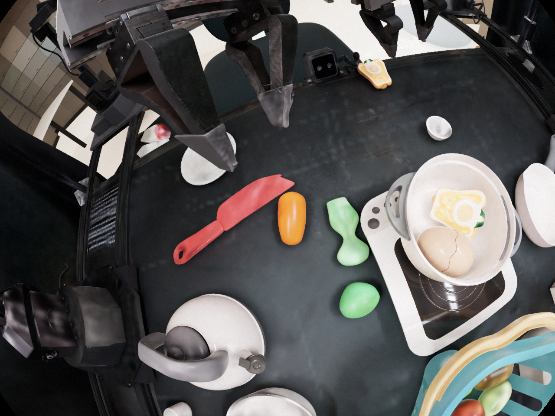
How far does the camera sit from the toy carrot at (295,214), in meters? It's about 0.246 metres away.
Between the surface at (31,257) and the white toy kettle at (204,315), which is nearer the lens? Pretty sure it's the white toy kettle at (204,315).
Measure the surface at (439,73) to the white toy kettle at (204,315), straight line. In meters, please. roughly 0.515 metres
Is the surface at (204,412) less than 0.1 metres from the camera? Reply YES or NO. NO.
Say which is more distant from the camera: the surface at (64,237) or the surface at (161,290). The surface at (64,237), by depth.
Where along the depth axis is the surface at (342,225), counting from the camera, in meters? Maybe 0.244 metres.
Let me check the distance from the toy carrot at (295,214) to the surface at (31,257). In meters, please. Roughly 0.538 metres in a straight line.
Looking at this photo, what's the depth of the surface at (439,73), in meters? The surface at (439,73) sits about 0.291 metres away.
